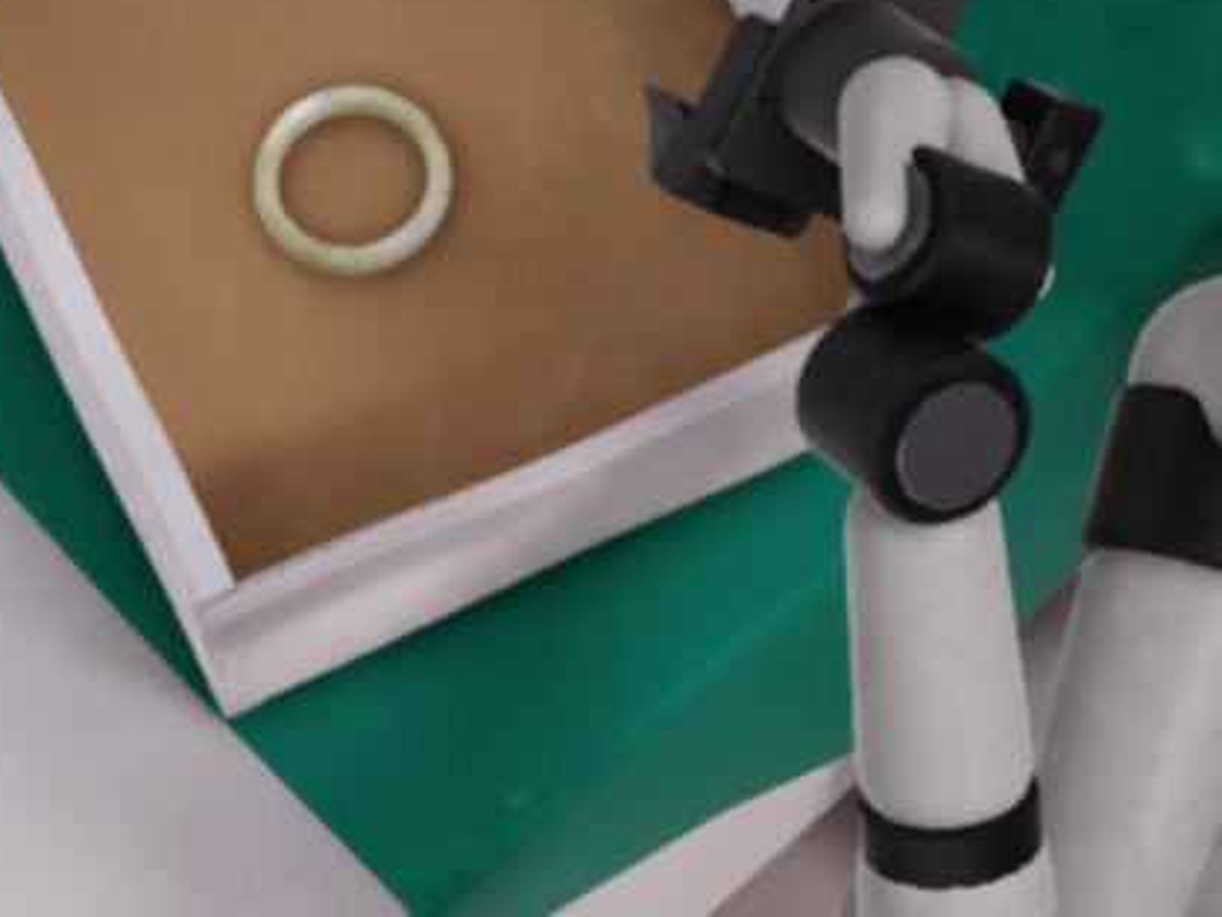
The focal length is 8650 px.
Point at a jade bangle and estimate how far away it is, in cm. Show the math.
Pixel: (432, 142)
Edges: (254, 178), (451, 178)
Size in the image = 451 - 254 = 197 px
Real size ≈ 8.0 cm
Depth = focal length · real size / size in the image = 8650 · 8.0 / 197 = 351.3 cm
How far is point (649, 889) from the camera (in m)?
3.77
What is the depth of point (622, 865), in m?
3.54
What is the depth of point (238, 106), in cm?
356.8
